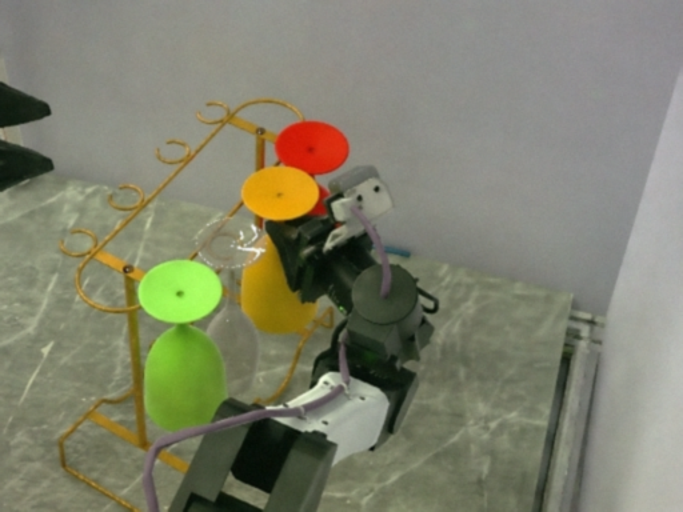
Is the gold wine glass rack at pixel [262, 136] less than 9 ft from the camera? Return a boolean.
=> true
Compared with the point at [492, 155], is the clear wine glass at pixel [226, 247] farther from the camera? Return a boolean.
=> false
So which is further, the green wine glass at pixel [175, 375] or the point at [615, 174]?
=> the point at [615, 174]
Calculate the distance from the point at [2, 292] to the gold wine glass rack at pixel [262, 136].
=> around 1.6 ft
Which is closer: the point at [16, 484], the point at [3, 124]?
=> the point at [3, 124]
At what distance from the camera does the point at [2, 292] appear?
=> around 5.1 ft
